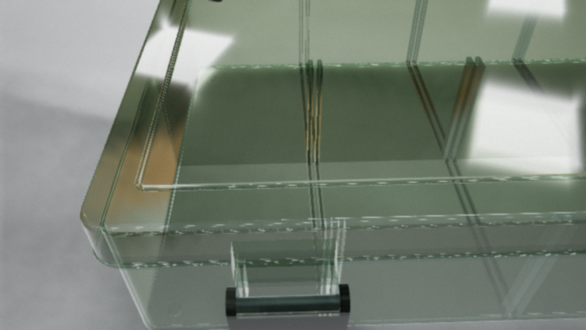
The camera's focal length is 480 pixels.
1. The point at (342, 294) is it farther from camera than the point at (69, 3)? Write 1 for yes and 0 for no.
0
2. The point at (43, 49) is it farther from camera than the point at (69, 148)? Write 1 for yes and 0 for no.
1
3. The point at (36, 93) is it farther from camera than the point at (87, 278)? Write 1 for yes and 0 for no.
1
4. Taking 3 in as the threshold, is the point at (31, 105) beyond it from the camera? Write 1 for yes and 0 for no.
1
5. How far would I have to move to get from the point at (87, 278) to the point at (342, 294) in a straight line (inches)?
Roughly 3.1 in.
